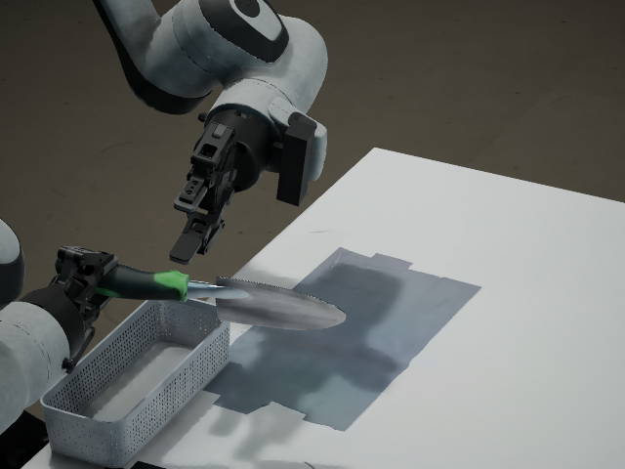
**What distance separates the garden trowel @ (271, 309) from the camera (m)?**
~2.43 meters.

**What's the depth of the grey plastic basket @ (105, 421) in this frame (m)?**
~2.43 meters.

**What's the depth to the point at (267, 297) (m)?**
~2.42 meters.

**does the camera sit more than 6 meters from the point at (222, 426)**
No.

